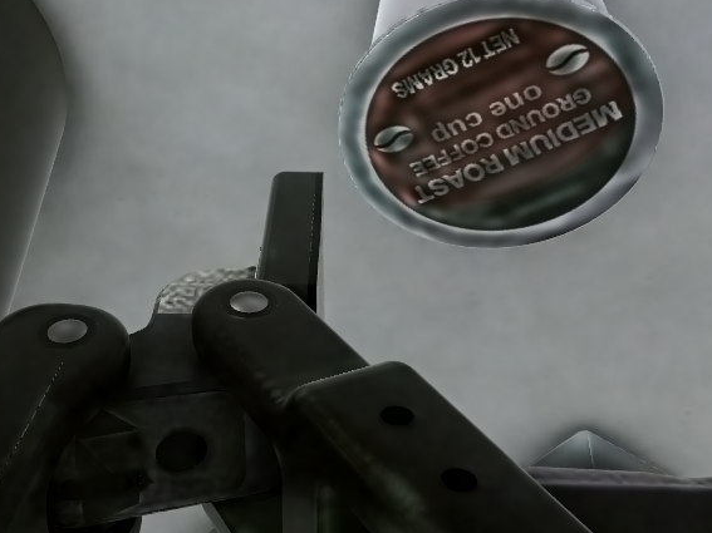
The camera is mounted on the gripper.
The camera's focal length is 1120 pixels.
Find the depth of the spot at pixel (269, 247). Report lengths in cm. 13.7 centimeters, roughly.
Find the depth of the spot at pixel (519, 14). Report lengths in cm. 16.1 centimeters, roughly.
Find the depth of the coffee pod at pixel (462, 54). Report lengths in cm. 16.6 centimeters, roughly.
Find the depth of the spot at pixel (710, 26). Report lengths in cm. 21.4 centimeters, roughly.
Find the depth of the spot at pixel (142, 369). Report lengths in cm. 11.7 centimeters, roughly.
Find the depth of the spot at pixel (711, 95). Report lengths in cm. 22.5 centimeters, roughly.
